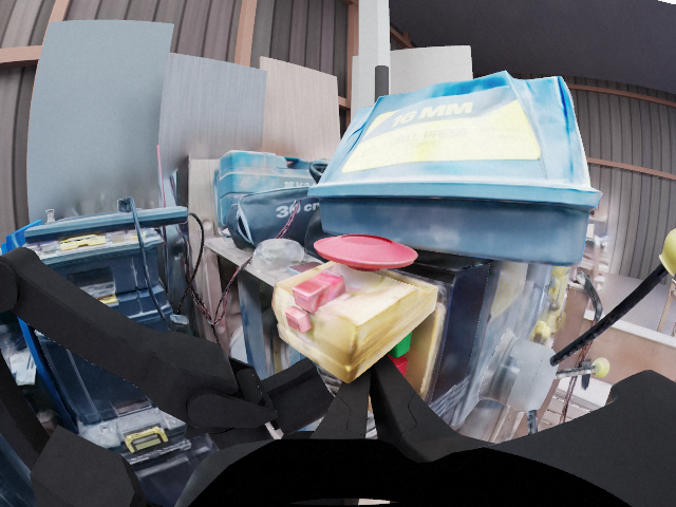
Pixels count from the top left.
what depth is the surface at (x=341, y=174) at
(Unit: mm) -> about 172 mm
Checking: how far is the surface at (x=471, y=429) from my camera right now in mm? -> about 390 mm
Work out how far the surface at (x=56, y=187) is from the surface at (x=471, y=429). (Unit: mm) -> about 1271 mm
